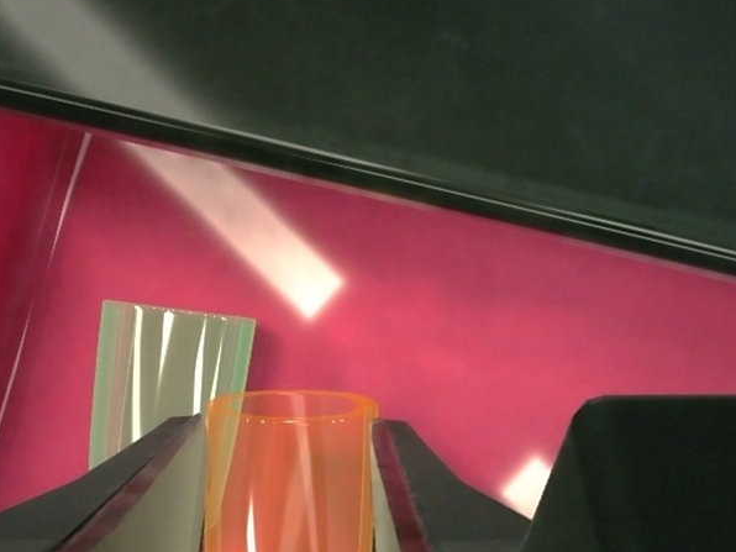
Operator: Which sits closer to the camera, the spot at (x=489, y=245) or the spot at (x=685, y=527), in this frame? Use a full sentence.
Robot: Looking at the spot at (x=489, y=245) and the spot at (x=685, y=527), the camera sits closer to the spot at (x=685, y=527).
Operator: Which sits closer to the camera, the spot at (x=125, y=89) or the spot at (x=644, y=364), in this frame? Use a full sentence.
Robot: Looking at the spot at (x=125, y=89) and the spot at (x=644, y=364), the camera sits closer to the spot at (x=125, y=89).
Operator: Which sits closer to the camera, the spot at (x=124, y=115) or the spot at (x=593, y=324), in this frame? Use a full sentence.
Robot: Looking at the spot at (x=124, y=115) and the spot at (x=593, y=324), the camera sits closer to the spot at (x=124, y=115).
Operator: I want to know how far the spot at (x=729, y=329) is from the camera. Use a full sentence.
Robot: The distance between the lens and the spot at (x=729, y=329) is 17.1 centimetres.
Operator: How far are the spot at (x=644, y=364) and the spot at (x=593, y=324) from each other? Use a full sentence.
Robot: A straight line from the spot at (x=644, y=364) to the spot at (x=593, y=324) would be 1.1 centimetres long.
